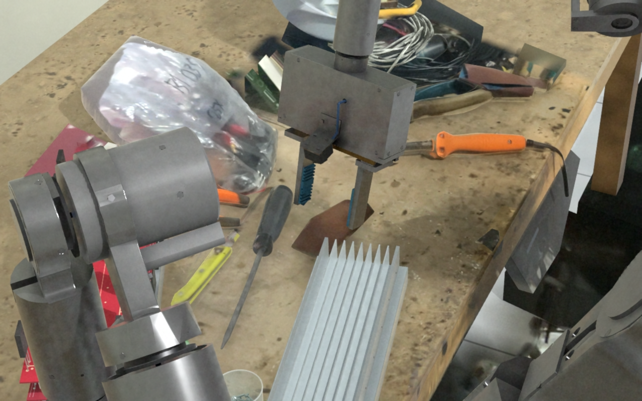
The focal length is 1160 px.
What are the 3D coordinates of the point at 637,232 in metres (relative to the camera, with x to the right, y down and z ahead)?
(0.599, 0.060, 2.185)

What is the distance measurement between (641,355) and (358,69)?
2.626 feet

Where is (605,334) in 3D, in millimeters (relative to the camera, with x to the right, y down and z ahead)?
(115, 54, 465)

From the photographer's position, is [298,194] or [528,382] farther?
[298,194]

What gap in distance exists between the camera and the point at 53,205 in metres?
0.565

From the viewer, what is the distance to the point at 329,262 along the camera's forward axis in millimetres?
1216

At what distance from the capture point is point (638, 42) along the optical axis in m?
2.040

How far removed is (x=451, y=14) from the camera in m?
1.668

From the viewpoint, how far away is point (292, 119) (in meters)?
1.277

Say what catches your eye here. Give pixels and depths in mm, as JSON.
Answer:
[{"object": "orange pliers", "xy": [231, 199], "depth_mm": 1364}, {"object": "silver finned heat sink", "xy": [354, 324], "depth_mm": 1177}, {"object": "yellow knife", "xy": [210, 262], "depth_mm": 1280}, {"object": "orange soldering iron", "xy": [450, 146], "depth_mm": 1417}, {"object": "small black scrap", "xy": [492, 241], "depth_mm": 1302}]

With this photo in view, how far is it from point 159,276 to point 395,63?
46.2 cm

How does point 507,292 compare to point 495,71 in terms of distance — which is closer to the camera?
point 495,71

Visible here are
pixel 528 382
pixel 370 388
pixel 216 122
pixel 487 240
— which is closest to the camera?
pixel 528 382

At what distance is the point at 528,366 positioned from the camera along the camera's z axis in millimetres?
530

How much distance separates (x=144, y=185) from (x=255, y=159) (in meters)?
0.823

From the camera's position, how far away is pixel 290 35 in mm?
1626

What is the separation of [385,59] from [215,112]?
247mm

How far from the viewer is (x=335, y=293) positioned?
47.77 inches
